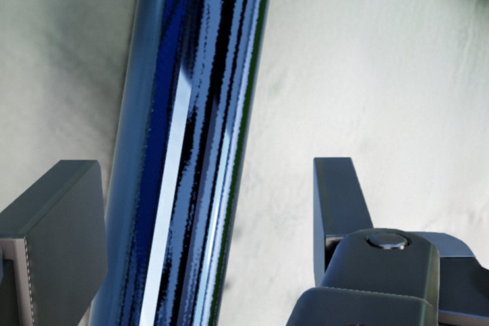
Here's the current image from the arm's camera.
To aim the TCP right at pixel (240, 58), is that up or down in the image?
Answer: up
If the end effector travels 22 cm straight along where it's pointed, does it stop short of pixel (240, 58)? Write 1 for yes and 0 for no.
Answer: 0
